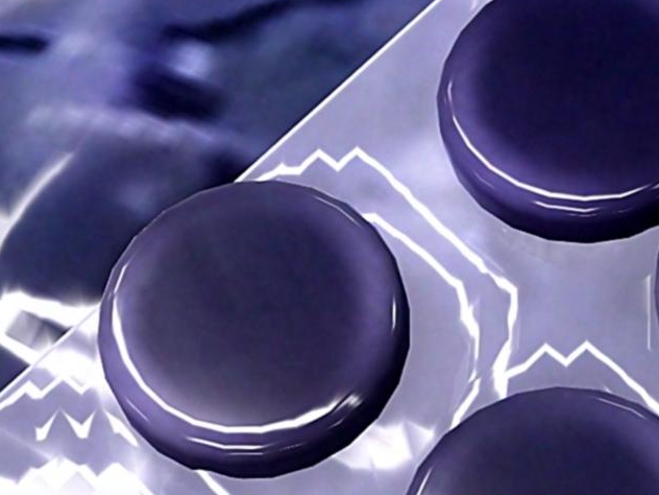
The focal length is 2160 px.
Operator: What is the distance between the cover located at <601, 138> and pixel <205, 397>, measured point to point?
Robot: 72 mm.
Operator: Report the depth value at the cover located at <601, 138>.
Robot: 330 mm.
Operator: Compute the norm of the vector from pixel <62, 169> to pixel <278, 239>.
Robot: 49 mm.
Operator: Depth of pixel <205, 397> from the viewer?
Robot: 322 mm.
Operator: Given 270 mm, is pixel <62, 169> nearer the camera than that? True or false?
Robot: False.
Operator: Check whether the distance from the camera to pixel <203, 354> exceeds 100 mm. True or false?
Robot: True.
